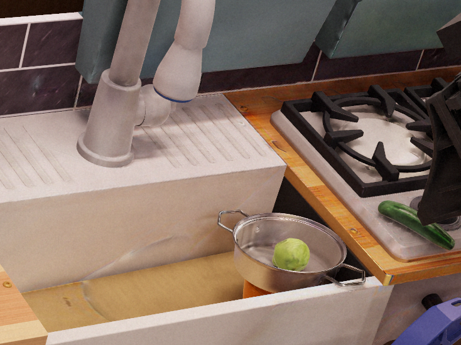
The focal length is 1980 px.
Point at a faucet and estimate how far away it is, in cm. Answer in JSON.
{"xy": [180, 60], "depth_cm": 151.6}
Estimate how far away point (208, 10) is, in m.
1.498
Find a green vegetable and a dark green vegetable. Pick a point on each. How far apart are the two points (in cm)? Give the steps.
Green vegetable: at (287, 250), depth: about 166.6 cm
Dark green vegetable: at (439, 233), depth: about 167.4 cm
Difference in the image plane: about 12.9 cm
Depth difference = 167.4 - 166.6 = 0.8 cm
Total distance = sqrt(difference in the image plane^2 + depth difference^2) = sqrt(12.9^2 + 0.8^2) = 12.9 cm
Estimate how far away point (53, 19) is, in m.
1.676
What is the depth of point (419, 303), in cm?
175.3
